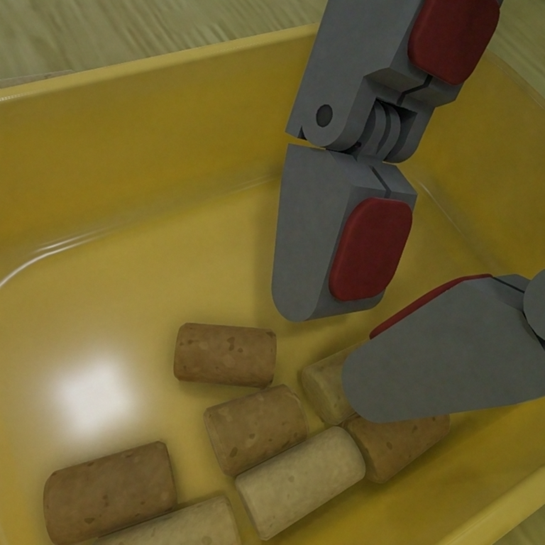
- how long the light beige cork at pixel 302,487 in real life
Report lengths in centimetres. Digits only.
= 3.9
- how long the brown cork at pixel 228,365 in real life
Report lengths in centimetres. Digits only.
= 3.4
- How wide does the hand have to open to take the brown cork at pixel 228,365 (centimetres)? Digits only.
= 2.0
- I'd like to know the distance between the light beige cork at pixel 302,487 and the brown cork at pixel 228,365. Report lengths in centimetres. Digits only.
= 4.4
